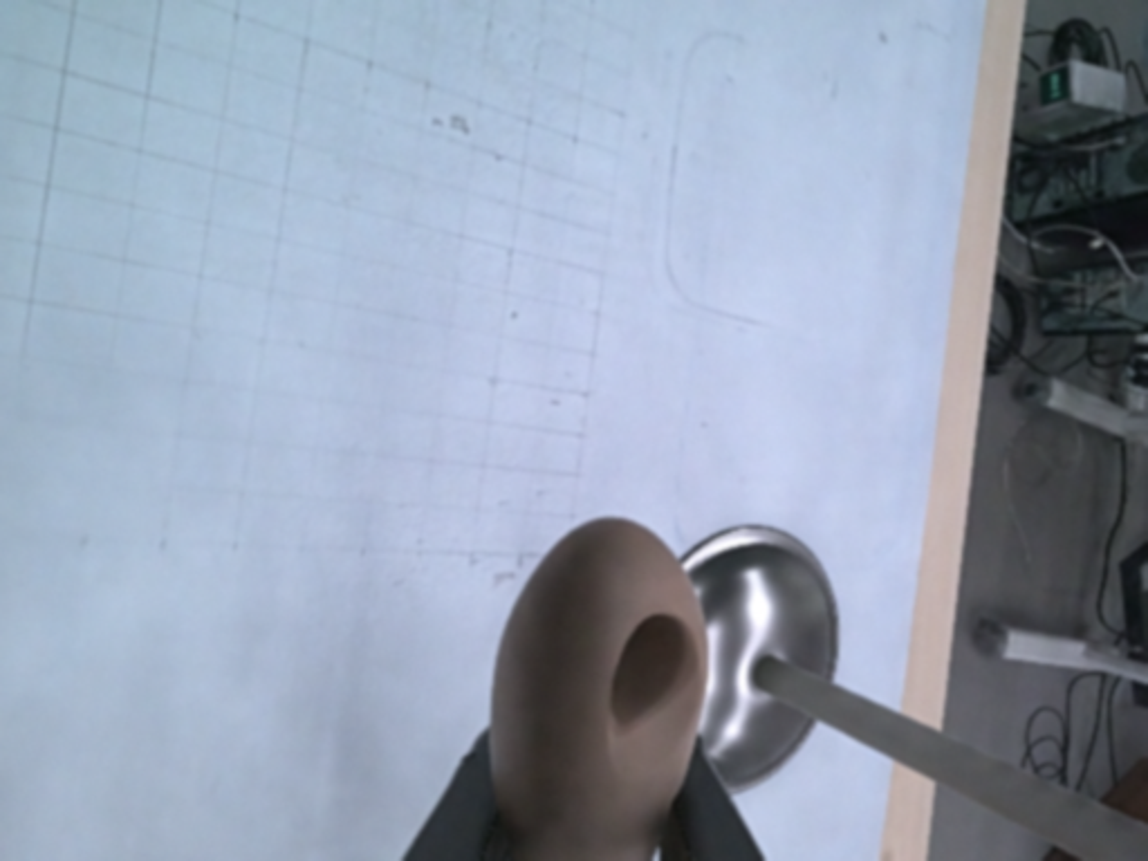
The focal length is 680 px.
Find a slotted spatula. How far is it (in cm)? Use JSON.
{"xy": [586, 725], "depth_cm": 5.5}
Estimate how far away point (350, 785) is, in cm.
28.4
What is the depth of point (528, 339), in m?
0.31
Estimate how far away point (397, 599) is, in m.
0.29
